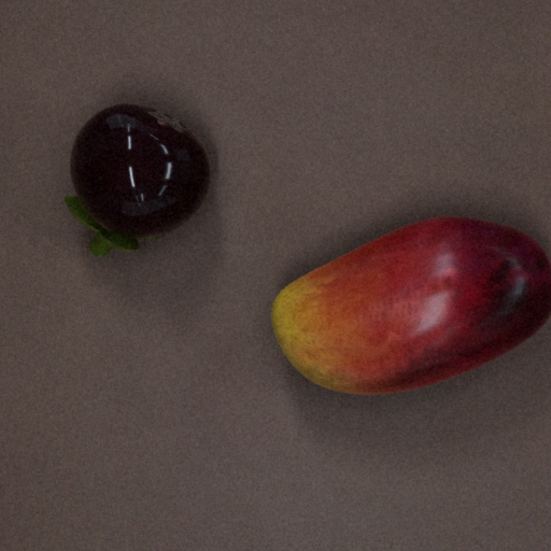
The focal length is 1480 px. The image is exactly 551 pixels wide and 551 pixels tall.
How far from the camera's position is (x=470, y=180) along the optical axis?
674mm

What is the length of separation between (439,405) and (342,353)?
0.065m

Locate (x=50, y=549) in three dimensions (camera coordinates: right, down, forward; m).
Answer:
(-0.101, 0.123, 0.670)

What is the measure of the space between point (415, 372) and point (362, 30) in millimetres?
168

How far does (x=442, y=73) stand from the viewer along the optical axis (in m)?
0.681

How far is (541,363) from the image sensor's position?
0.661m

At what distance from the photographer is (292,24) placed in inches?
27.17

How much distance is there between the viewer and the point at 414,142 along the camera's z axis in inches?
26.71

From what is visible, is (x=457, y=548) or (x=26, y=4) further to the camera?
(x=26, y=4)

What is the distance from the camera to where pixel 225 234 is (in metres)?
0.681

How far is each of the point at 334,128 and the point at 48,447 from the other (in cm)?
19.5

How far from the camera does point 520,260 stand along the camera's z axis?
0.617 metres

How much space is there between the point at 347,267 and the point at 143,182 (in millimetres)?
94

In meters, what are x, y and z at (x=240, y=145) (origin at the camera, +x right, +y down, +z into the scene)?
(-0.016, -0.060, 0.685)

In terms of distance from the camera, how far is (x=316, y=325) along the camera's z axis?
627 mm

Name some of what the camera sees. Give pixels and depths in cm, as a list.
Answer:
- dark purple plum [151,195]: 63.3 cm
